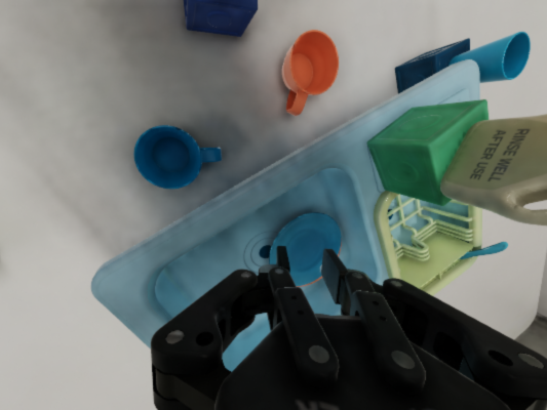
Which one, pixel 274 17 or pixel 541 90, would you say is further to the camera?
pixel 541 90

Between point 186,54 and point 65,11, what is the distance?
92mm

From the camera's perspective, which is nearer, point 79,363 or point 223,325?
point 223,325

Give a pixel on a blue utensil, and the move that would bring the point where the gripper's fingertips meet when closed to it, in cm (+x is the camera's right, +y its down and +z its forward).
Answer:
[499,247], offset (25.9, 1.2, 12.0)

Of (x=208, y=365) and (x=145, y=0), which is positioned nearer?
(x=208, y=365)

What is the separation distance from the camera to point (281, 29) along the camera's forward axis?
0.233 m

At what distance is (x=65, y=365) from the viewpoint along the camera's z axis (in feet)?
0.802

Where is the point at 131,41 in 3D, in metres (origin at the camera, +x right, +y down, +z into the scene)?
(-0.127, -0.145, 0.189)

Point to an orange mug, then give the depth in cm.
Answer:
[306,74], 25.4 cm

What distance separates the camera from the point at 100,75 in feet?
0.613

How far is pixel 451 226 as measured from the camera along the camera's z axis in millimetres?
307

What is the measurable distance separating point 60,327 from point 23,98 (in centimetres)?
23.3

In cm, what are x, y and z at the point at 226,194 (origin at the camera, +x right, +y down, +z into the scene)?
(-3.7, -0.8, 16.7)

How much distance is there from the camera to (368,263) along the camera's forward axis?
10.46 inches

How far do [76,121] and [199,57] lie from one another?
128mm

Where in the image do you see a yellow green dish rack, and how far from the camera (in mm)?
[443, 264], 293 mm

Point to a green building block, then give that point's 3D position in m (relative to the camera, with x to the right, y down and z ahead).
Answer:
(409, 149), at (0.095, -0.039, 0.159)

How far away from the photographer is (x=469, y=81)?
0.218 meters

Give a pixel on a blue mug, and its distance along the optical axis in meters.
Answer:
[164,145], 0.218 meters

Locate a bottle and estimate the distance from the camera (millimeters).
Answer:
(519, 167), 126 millimeters

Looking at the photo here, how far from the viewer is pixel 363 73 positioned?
28.5 cm

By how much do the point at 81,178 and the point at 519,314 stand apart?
3.774 feet

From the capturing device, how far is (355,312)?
0.324 feet
